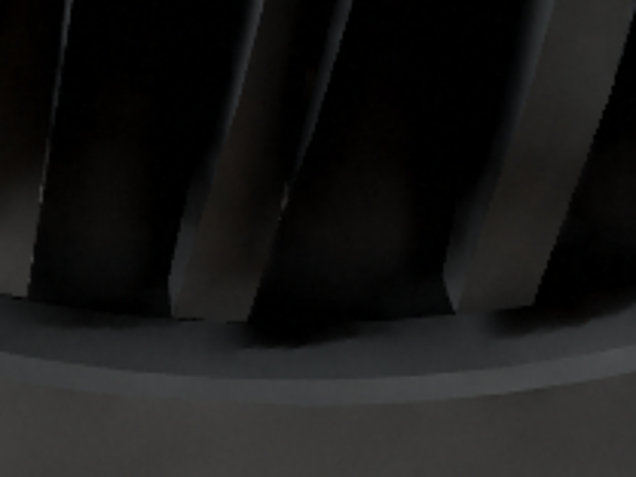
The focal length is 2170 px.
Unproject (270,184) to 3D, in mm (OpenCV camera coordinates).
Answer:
(-2, -2, 87)

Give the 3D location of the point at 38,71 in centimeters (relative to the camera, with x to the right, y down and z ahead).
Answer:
(-1.1, -0.7, 8.6)

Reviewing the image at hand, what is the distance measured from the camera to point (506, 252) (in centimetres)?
9.1

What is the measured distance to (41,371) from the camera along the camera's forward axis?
0.091 metres

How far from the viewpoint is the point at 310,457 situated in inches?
3.68

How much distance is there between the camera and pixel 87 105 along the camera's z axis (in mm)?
92

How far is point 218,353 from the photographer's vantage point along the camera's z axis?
94mm

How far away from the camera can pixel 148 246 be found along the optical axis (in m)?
0.095

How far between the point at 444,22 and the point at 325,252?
1.2cm

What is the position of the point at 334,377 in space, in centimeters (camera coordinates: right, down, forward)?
(0.1, 0.6, 9.3)

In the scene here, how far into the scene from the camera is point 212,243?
0.293 ft

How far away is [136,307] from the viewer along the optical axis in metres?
0.096

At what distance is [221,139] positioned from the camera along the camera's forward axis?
0.086m
